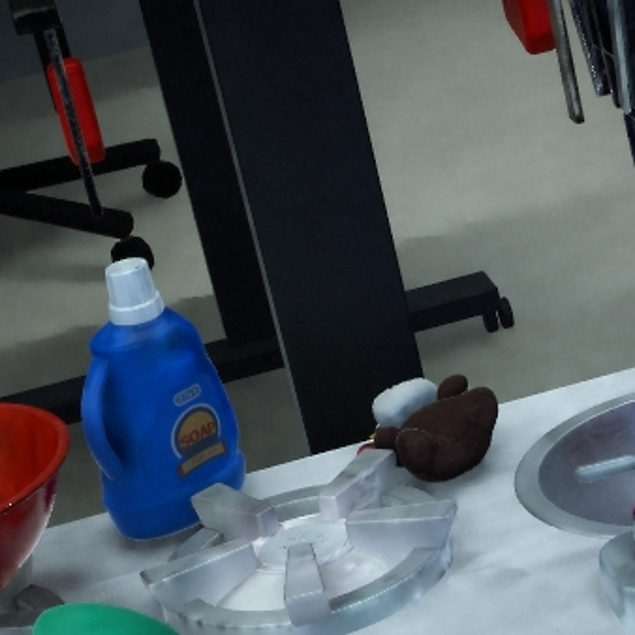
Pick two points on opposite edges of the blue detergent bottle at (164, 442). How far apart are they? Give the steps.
Physical span ≈ 9.9 cm
Edge pixels: (132, 325), (188, 527)
Span in the image = √((188 − 132)² + (527 − 325)²) = 210 px
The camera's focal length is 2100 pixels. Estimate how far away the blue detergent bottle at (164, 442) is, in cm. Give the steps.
Distance from the camera = focal length × physical span ÷ span in the image = 2100 × 9.9 ÷ 210 = 99.0 cm
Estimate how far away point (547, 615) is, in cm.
84.4
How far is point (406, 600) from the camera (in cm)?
87.3
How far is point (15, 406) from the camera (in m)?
0.959
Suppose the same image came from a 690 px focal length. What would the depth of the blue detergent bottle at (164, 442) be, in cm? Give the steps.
Distance from the camera = focal length × physical span ÷ span in the image = 690 × 9.9 ÷ 210 = 32.5 cm
